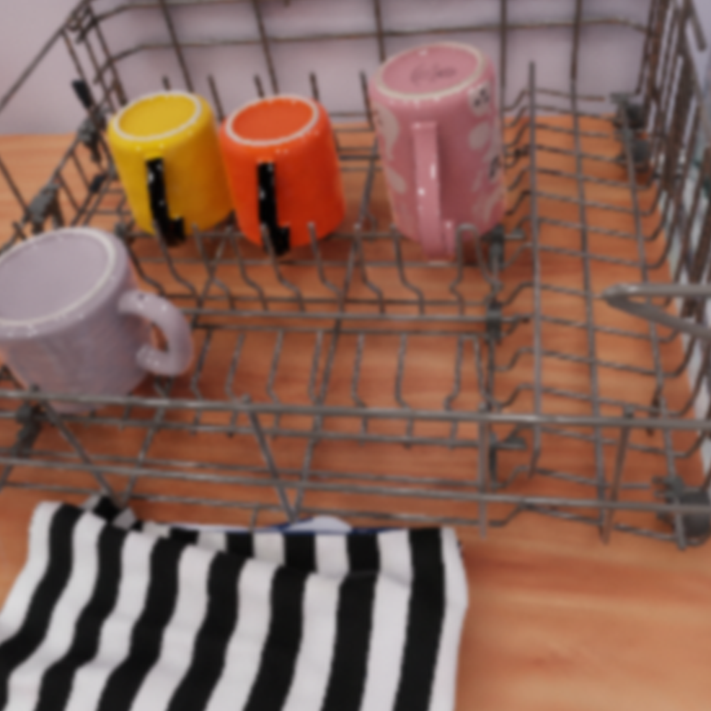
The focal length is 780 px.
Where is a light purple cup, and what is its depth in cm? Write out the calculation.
Position in the image: (96, 339)
Endpoints: (13, 245), (134, 387)
Span in pixels = √((134 - 13)² + (387 - 245)²) = 187 px
Physical span ≈ 12.2 cm
Depth = focal length · physical span / span in pixels = 780 · 12.2 / 187 = 50.9 cm
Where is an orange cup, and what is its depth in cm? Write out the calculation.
Position in the image: (306, 182)
Endpoints: (266, 96), (300, 245)
Span in pixels = √((300 - 266)² + (245 - 96)²) = 153 px
Physical span ≈ 11.6 cm
Depth = focal length · physical span / span in pixels = 780 · 11.6 / 153 = 59.1 cm
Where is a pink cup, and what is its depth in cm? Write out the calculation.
Position in the image: (464, 161)
Endpoints: (382, 163), (501, 140)
Span in pixels = √((501 - 382)² + (163 - 140)²) = 121 px
Physical span ≈ 8.3 cm
Depth = focal length · physical span / span in pixels = 780 · 8.3 / 121 = 53.5 cm
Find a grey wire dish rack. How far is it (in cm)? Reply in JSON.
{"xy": [676, 510], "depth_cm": 36.3}
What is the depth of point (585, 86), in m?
0.716
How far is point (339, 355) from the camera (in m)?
0.579
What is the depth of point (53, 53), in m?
0.781
